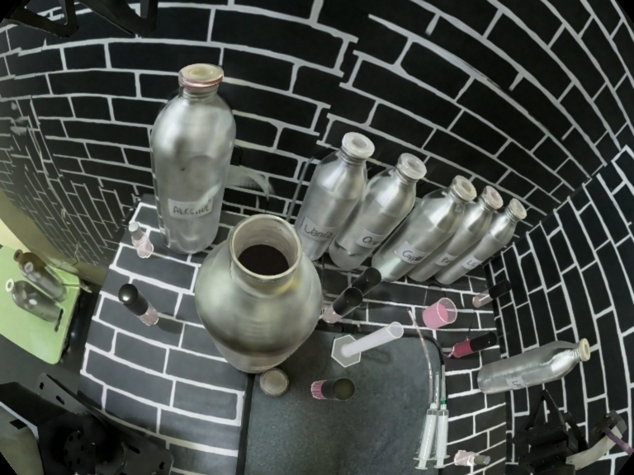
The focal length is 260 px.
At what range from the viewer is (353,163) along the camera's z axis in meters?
0.264

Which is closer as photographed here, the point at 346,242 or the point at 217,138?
the point at 217,138

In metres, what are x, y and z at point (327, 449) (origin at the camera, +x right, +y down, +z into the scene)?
(0.013, 0.275, 0.263)

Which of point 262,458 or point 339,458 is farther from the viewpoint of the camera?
point 339,458

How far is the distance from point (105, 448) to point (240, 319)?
24.4cm

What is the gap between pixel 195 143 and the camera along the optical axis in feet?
0.674

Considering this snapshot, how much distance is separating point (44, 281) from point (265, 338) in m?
0.948

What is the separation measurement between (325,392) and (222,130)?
286 millimetres

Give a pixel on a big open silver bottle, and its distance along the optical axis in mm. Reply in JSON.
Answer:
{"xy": [257, 310], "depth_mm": 142}

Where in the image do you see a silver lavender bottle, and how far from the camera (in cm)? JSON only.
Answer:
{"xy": [563, 354], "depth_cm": 23.3}

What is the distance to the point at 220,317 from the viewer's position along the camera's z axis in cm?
14.3

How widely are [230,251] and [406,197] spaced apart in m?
0.221

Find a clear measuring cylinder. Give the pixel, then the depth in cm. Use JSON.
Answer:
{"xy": [347, 346], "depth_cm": 32.8}

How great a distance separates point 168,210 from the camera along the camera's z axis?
0.273 metres

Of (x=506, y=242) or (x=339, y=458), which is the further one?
(x=506, y=242)

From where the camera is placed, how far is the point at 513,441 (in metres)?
0.178

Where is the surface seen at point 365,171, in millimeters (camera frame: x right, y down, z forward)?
(53, -73, 279)

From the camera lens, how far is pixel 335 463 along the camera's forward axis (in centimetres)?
25.4

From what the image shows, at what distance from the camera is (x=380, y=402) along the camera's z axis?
0.317m

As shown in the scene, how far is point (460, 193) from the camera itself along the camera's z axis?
0.882 ft
